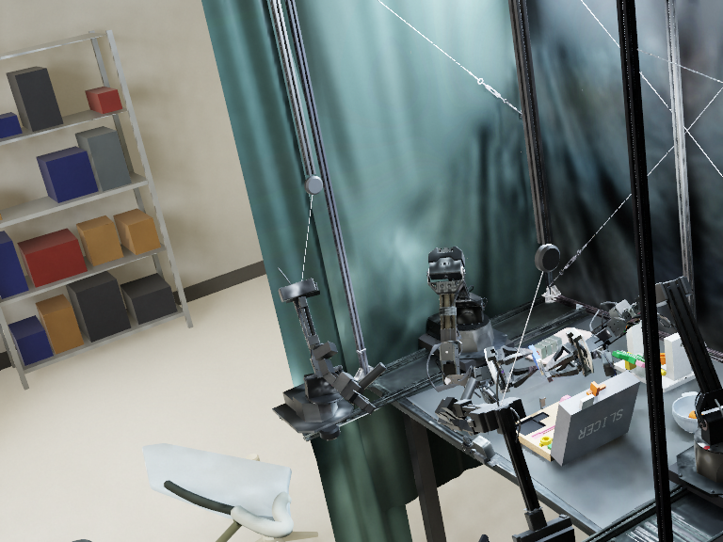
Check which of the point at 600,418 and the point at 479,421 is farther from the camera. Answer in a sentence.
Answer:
Checking the point at 600,418 against the point at 479,421, the farther from the camera turns out to be the point at 600,418.
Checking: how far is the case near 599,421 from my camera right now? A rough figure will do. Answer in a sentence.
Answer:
In camera coordinates, the case near 599,421 has a depth of 2.1 m.
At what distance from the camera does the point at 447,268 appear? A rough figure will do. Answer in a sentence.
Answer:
The estimated depth of the point at 447,268 from the camera is 2.4 m.
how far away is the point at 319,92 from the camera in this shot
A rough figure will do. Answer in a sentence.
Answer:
By my estimate, the point at 319,92 is 2.5 m from the camera.
